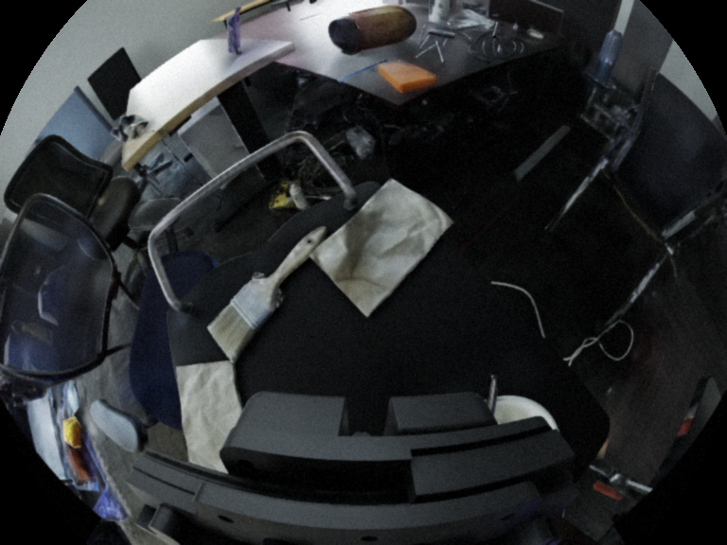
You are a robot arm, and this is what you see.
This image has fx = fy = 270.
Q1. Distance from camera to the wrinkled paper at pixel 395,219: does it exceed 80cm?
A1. no

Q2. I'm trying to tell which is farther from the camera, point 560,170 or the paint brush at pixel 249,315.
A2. point 560,170

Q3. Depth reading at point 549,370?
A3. approximately 24.3cm

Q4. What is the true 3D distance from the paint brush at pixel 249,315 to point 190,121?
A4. approximately 133.2cm

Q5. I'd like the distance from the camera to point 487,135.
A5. approximately 127.1cm

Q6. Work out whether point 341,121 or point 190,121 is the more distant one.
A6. point 341,121

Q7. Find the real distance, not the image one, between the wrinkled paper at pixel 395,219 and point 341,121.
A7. approximately 146.9cm

